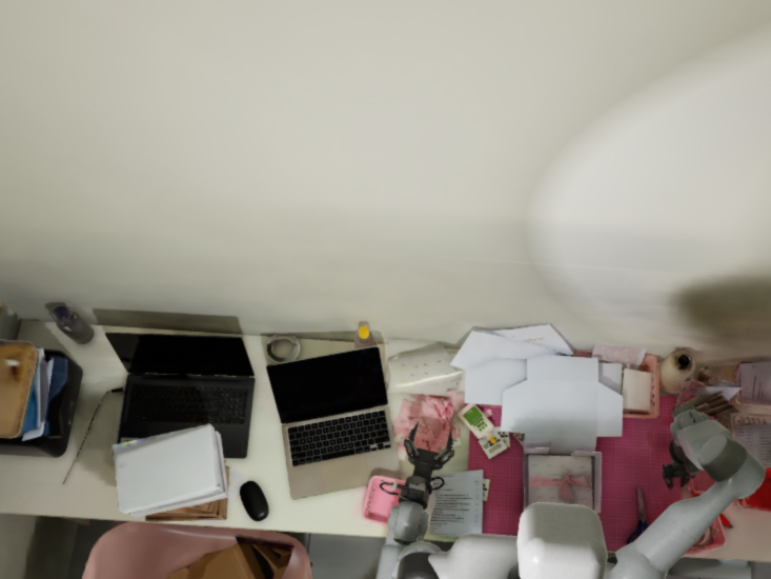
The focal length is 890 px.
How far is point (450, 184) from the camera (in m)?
1.729
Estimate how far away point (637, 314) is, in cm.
229.9
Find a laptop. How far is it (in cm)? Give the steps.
Pixel: (345, 411)
Edge pixels: (322, 354), (346, 489)
Apparent size = sqrt((346 - 322)**2 + (489 - 354)**2) = 137 px
Real size ~ 38.6 cm
Distance from the camera = focal length * real size / apparent size = 890 * 38.6 / 137 = 250.8 cm
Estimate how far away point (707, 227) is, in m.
1.833
